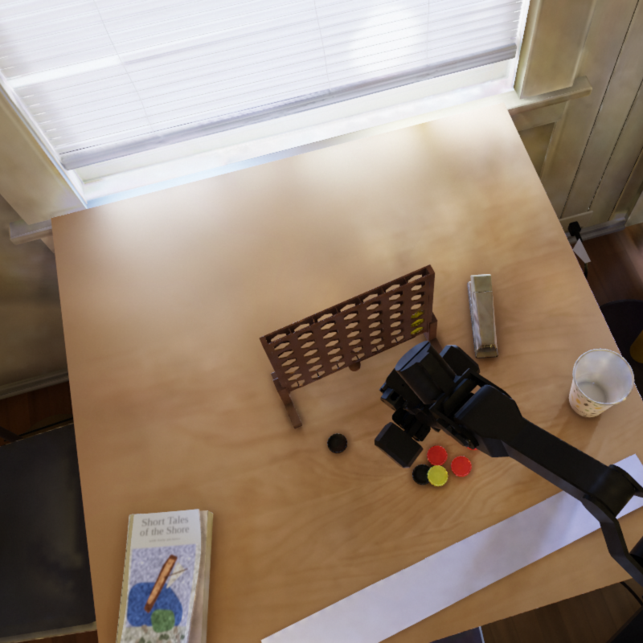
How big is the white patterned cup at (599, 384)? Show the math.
True size ~ 8.8 cm
Edge pixels: (582, 353), (611, 405)
Size in the image = sqrt((611 - 582)**2 + (405 - 353)**2) = 60 px
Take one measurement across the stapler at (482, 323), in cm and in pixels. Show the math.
True size ~ 13.8 cm
Edge pixels: (478, 275), (486, 357)
Size in the image = sqrt((486 - 478)**2 + (357 - 275)**2) = 82 px
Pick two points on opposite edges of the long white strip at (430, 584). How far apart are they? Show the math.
True size ~ 7.4 cm
Edge pixels: (419, 561), (443, 608)
Size in the image = sqrt((443 - 419)**2 + (608 - 561)**2) = 53 px
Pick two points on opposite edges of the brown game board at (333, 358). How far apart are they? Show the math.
True size ~ 27.3 cm
Edge pixels: (274, 384), (434, 315)
Size in the image = sqrt((434 - 274)**2 + (384 - 315)**2) = 174 px
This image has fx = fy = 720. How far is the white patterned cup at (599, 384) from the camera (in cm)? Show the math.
Distance from the camera = focal length * true size / size in the image = 720 * 8.8 / 60 = 105.6 cm
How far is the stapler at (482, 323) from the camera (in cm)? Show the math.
Distance from the camera = focal length * true size / size in the image = 720 * 13.8 / 82 = 121.2 cm
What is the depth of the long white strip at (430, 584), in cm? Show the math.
Distance from the camera = focal length * true size / size in the image = 720 * 7.4 / 53 = 100.5 cm
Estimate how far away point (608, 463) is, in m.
1.124
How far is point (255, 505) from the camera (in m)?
1.118
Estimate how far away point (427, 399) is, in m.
0.918
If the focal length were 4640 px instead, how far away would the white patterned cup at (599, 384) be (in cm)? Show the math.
Distance from the camera = focal length * true size / size in the image = 4640 * 8.8 / 60 = 680.5 cm
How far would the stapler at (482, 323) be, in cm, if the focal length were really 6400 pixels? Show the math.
Distance from the camera = focal length * true size / size in the image = 6400 * 13.8 / 82 = 1077.1 cm
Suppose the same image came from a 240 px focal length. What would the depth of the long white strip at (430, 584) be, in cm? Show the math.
Distance from the camera = focal length * true size / size in the image = 240 * 7.4 / 53 = 33.5 cm
